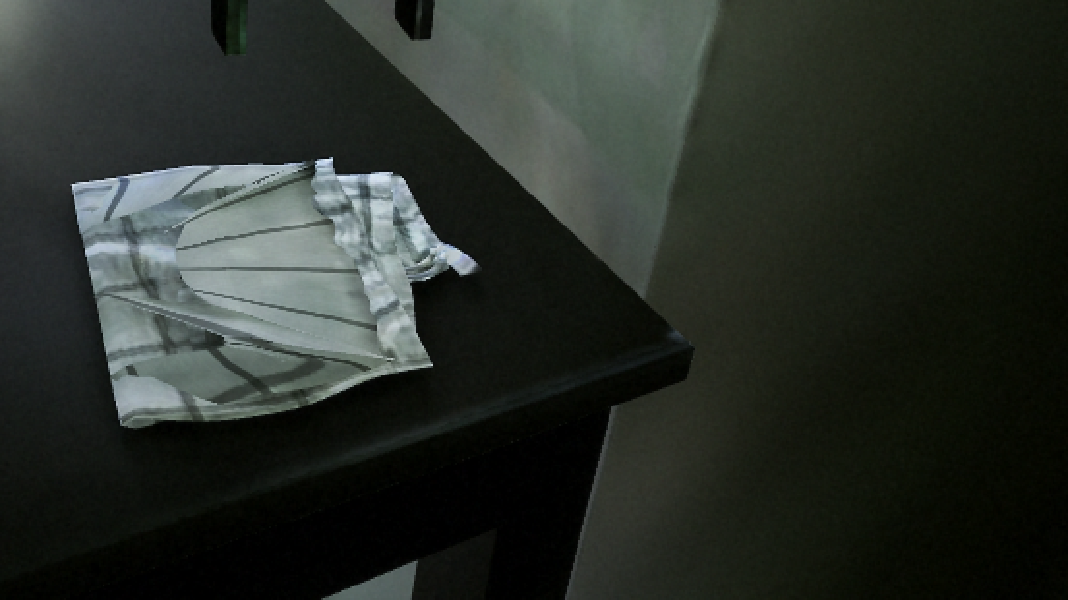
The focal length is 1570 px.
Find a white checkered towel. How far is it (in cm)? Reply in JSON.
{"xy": [233, 328], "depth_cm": 57.3}
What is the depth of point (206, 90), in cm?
72.5
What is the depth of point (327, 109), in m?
0.73
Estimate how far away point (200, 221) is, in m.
0.62
